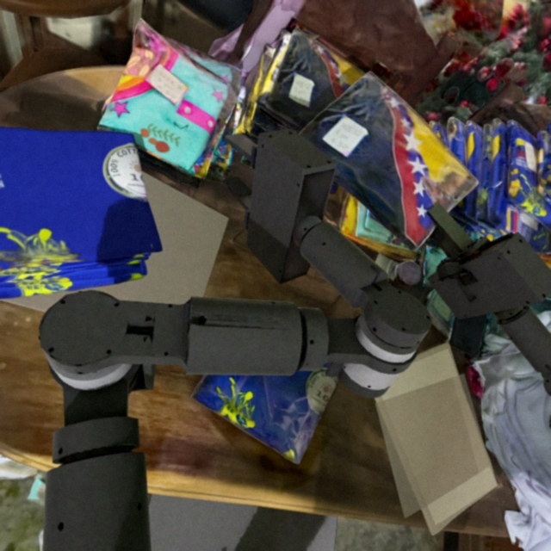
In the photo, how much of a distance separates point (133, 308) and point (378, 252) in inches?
25.13

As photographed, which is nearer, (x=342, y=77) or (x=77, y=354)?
(x=77, y=354)

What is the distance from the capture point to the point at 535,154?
67.9 centimetres

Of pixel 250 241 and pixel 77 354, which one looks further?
pixel 250 241

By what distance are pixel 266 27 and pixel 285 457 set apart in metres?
0.781

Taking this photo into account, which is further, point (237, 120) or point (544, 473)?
point (544, 473)

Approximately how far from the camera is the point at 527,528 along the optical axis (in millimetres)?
796

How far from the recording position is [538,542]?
0.783 meters

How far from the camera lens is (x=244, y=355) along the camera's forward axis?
0.310 meters

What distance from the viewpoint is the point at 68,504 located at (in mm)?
268

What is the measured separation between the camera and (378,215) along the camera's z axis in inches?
21.18

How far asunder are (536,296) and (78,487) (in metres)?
0.520

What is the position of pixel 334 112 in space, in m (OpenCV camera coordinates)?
(0.085, -0.235, 0.551)

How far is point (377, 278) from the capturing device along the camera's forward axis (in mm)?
365

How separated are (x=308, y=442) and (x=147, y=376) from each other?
14.85 inches

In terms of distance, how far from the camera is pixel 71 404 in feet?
1.060

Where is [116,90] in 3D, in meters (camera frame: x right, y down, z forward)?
(-0.244, -0.284, 0.589)
